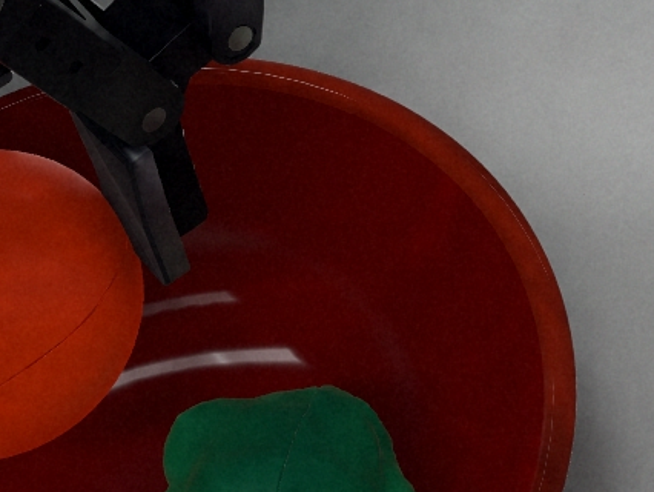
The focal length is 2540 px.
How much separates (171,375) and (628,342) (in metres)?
0.09

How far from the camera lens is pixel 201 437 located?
45.0cm

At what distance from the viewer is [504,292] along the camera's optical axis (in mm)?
464

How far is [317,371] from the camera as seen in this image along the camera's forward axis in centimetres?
50.5

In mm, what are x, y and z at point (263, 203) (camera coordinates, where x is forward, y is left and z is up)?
(506, 13, 8)

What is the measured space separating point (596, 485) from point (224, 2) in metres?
0.14

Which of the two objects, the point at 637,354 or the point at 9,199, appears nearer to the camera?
the point at 9,199

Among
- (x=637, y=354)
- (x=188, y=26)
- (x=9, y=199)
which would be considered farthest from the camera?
(x=637, y=354)

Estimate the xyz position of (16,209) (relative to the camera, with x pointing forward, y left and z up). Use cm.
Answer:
(43.2, 5.3, 0.6)

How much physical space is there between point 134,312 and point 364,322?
0.07 m

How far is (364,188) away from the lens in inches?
19.35

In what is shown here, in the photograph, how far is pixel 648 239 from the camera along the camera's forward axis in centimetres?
52.1

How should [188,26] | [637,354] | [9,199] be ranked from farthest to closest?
[637,354]
[9,199]
[188,26]

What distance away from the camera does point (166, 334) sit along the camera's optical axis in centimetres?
51.5

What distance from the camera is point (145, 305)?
0.52m

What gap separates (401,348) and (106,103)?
0.12 metres

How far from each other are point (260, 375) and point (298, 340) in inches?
0.41

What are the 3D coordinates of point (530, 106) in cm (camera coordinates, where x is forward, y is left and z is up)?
(54.5, -4.4, 3.0)

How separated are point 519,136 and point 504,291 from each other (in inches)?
3.29

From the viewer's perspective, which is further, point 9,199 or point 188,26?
point 9,199

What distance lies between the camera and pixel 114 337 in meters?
0.44

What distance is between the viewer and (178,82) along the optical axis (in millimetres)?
414
